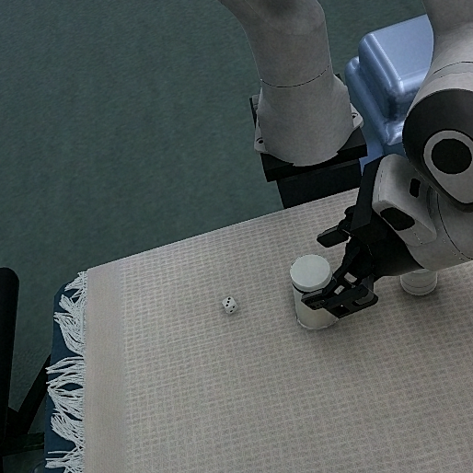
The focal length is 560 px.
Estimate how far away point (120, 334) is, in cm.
80.9
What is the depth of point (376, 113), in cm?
104.6
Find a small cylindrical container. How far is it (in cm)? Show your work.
Location: (428, 288)
Edges: (402, 286), (437, 283)
Span in the image = sqrt((437 - 402)**2 + (286 - 283)**2) = 35 px
Real span ~ 4.5 cm
Depth = focal length * real span / span in the image = 560 * 4.5 / 35 = 72.0 cm
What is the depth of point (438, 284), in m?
0.744
